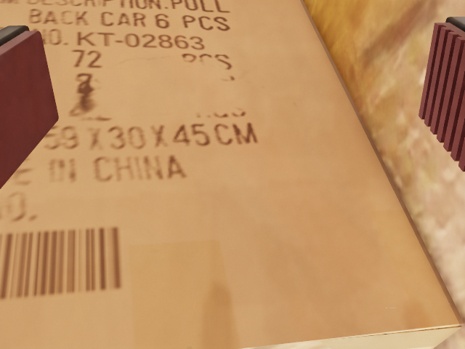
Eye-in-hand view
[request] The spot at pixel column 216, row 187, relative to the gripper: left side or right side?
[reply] left
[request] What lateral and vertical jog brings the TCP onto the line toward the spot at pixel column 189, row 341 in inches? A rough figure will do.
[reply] left 1 in; down 6 in
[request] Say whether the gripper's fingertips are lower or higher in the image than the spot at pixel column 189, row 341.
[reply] higher
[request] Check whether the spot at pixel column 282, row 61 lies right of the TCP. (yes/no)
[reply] yes
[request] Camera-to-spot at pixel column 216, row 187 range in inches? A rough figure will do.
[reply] about 11 in
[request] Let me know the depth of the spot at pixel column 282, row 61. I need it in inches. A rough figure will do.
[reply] about 15 in
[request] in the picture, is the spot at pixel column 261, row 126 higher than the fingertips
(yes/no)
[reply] no
